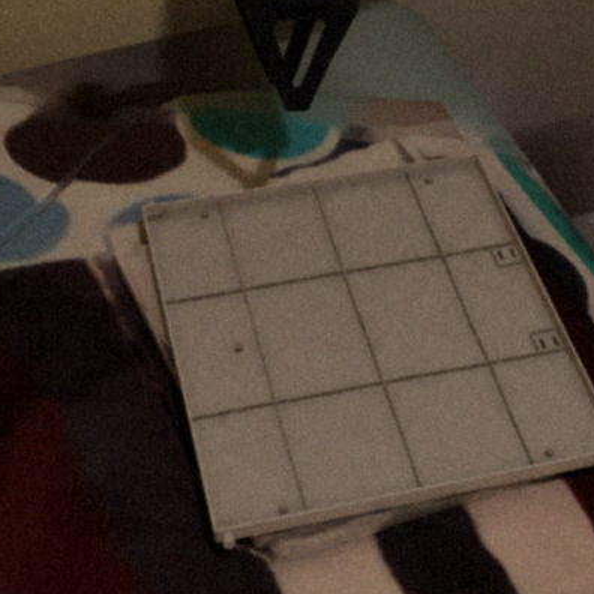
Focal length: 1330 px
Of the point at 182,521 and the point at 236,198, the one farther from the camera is the point at 236,198.
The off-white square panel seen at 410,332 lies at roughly 84.5 cm from the camera.
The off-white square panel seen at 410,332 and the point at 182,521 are 19.1 cm apart.
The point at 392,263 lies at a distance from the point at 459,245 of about 5.1 cm.
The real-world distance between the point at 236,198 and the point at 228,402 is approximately 18.4 cm.
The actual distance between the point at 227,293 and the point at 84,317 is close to 9.9 cm.
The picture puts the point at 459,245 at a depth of 90.1 cm.
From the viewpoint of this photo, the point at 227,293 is 87.2 cm away.
